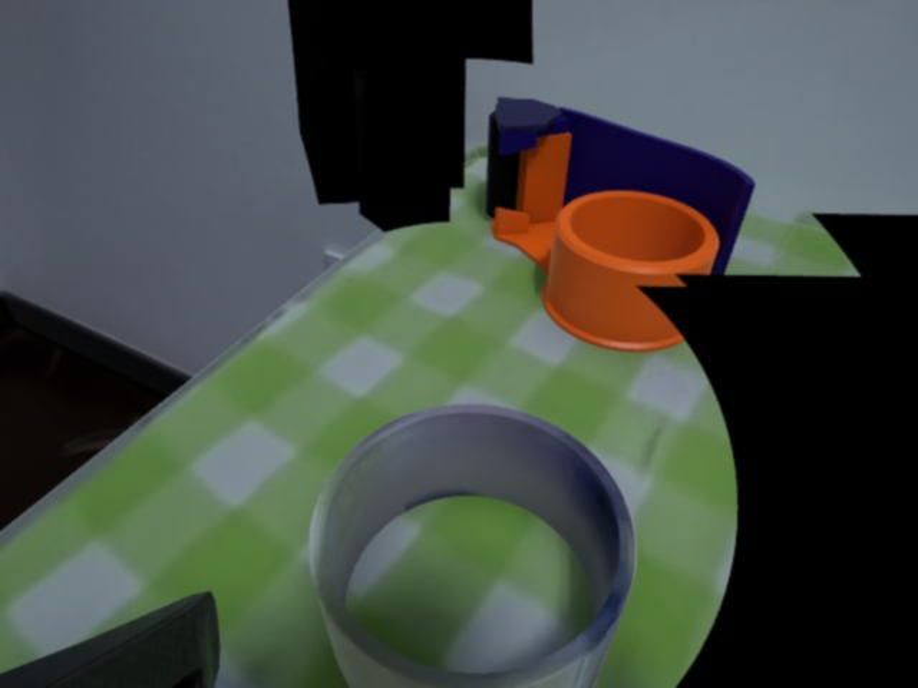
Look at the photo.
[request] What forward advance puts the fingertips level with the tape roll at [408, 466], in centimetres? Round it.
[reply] It's 10 cm.
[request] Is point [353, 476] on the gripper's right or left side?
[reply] My answer: left.
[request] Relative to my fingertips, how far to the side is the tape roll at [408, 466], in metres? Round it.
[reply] Roughly 0.02 m left.
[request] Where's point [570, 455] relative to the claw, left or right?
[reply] Pretty sure it's right.
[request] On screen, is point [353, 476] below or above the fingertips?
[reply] Point [353, 476] appears above the fingertips in the picture.
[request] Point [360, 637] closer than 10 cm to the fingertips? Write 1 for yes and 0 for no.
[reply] 1
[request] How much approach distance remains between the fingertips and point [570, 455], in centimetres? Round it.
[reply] I'd say 8 cm.
